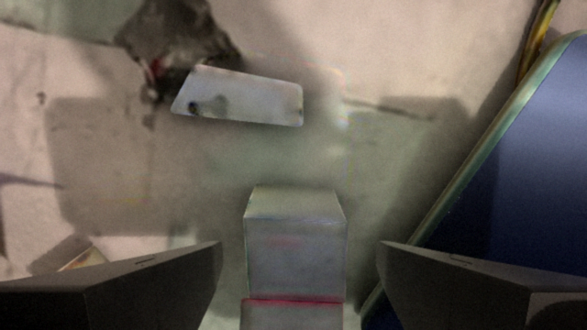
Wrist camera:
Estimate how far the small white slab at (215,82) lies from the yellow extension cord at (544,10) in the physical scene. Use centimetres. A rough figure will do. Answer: 14 cm.
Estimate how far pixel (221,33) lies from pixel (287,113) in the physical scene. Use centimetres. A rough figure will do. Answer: 5 cm.
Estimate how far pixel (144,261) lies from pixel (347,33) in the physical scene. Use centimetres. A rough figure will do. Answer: 12 cm.
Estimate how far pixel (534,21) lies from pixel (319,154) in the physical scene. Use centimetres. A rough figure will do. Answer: 11 cm.
